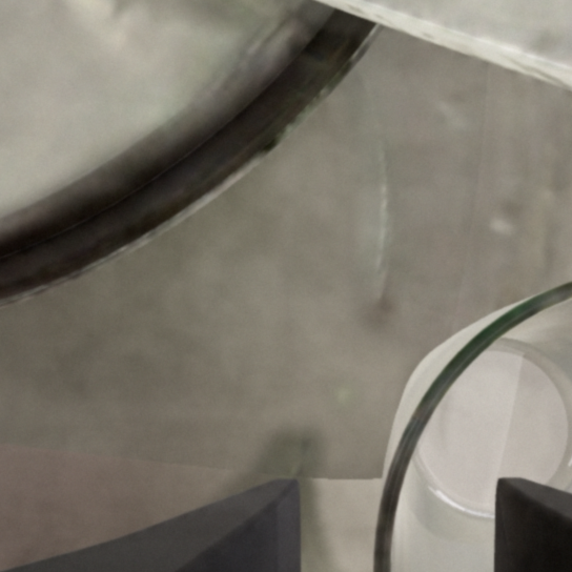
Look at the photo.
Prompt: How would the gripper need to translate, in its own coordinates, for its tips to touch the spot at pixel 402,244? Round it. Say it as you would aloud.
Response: right: zero centimetres, up: one centimetre and forward: thirteen centimetres

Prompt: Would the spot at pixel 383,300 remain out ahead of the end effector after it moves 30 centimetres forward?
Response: no

